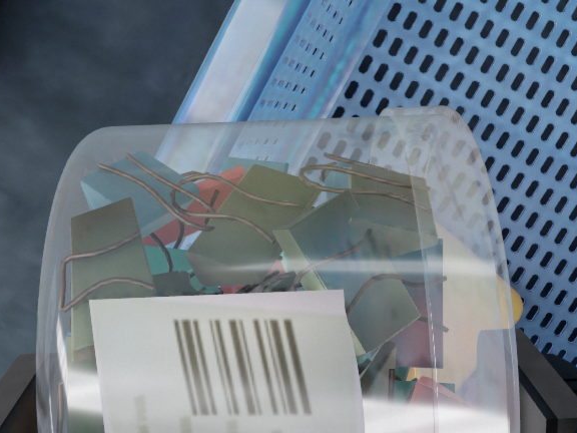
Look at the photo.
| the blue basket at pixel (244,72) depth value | 24.5 cm |
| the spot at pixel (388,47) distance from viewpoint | 34.1 cm |
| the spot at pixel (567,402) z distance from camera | 11.9 cm |
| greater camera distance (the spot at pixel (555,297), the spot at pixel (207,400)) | The spot at pixel (555,297) |
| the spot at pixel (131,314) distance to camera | 12.7 cm |
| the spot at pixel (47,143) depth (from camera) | 34.7 cm |
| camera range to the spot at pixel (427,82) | 34.5 cm |
